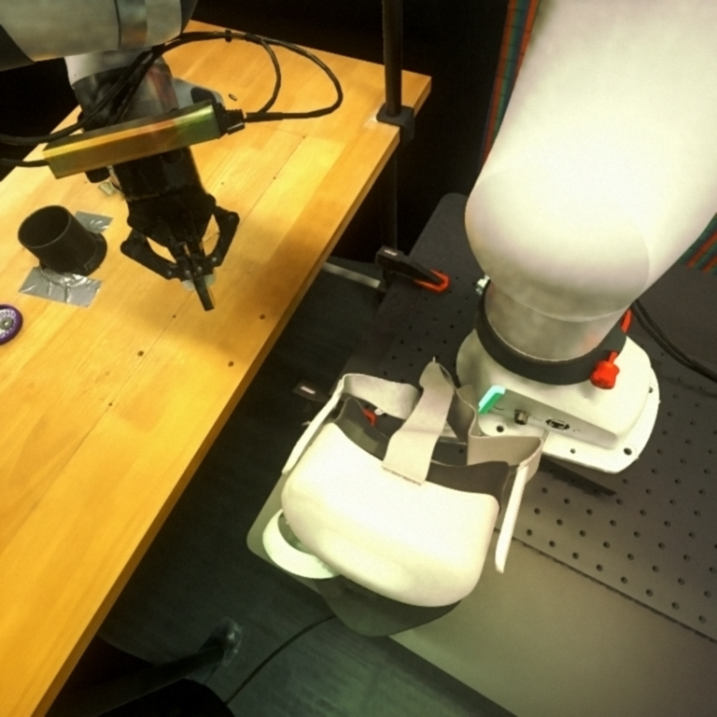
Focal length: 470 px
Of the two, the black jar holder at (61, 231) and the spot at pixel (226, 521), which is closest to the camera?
The black jar holder at (61, 231).
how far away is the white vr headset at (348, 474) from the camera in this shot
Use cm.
Approximately 35.9cm.
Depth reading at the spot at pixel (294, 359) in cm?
Approximately 159.8cm.
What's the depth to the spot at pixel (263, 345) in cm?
Approximately 64.7cm.
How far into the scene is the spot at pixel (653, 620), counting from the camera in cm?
Approximately 48.7cm.
